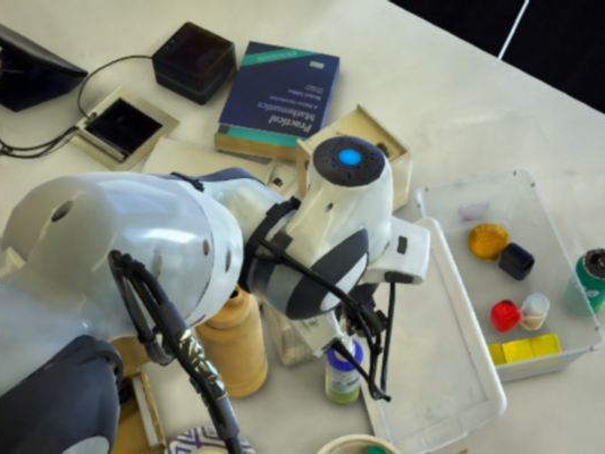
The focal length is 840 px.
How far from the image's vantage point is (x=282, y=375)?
1295mm

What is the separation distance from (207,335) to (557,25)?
6.760ft

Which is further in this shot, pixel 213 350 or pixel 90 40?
pixel 90 40

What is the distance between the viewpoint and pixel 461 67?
1640 mm

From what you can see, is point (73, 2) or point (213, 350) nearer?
point (213, 350)

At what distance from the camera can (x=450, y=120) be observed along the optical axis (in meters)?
1.567

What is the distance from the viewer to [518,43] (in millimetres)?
2712

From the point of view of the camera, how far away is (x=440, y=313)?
4.061 ft

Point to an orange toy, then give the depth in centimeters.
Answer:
(484, 240), 139.1 centimeters

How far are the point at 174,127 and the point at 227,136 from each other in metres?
0.131

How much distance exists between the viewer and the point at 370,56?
166.2 cm

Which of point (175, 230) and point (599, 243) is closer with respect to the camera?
point (175, 230)

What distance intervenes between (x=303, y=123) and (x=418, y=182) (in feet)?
0.756

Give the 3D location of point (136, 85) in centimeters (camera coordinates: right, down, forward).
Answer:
(-32.2, -27.5, 163.0)

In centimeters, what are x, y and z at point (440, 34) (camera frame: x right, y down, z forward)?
(27.8, -38.7, 169.1)

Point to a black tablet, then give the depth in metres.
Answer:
(23,86), 1.580 metres

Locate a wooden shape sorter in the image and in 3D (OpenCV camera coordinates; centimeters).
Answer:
[400,185], at (16.3, -6.9, 140.1)

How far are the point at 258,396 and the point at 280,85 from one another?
0.593 meters

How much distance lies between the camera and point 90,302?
18.85 inches

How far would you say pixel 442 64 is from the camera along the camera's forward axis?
1.646 meters
